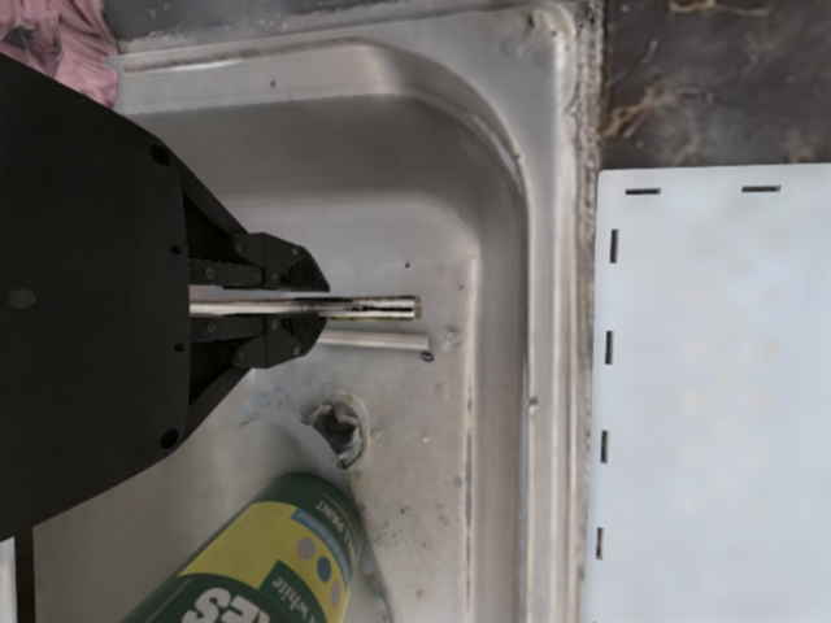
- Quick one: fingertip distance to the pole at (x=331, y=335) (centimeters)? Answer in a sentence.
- From the end effector fingertips to the pole at (x=331, y=335) it is 10.6 cm.
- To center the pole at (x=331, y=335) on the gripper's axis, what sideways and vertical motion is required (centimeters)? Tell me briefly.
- Move the gripper 2.8 cm left and 3.0 cm down.
